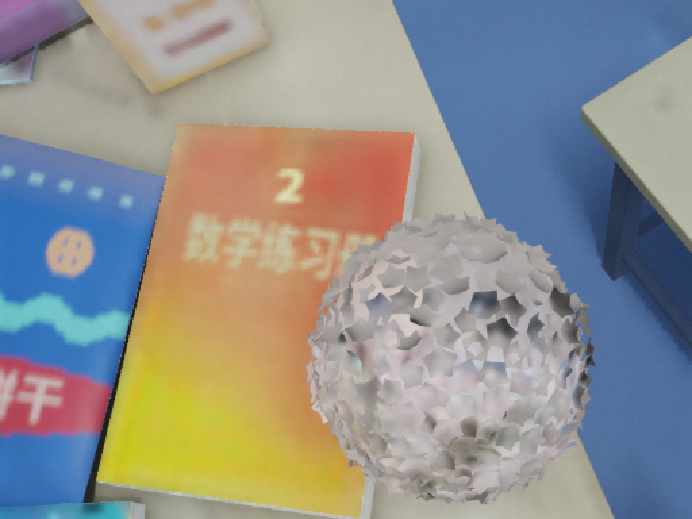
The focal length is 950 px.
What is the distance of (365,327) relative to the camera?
0.386 meters

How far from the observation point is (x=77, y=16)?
2.166ft

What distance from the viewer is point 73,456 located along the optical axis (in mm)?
545

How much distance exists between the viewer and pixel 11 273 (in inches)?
22.98

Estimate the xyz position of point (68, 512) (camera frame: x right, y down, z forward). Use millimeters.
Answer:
(-158, 144, 537)

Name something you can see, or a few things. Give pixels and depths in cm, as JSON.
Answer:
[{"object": "potted flower plant", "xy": [479, 399], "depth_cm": 37.1}]

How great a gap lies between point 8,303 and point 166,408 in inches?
4.93

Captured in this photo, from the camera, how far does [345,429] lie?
39.9 cm

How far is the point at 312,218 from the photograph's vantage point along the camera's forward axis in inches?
22.01

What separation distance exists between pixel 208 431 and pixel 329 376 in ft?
0.509

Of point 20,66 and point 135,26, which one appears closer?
point 135,26

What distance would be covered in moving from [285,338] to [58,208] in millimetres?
175

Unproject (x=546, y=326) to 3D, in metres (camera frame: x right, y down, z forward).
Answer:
(0.082, 0.027, 0.387)

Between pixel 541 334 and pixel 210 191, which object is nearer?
pixel 541 334

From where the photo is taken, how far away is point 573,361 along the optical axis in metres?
0.394

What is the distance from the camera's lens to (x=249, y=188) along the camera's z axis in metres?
0.575

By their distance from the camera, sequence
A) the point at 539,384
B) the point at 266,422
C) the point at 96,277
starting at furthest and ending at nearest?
the point at 96,277
the point at 266,422
the point at 539,384

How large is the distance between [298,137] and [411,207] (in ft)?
0.269
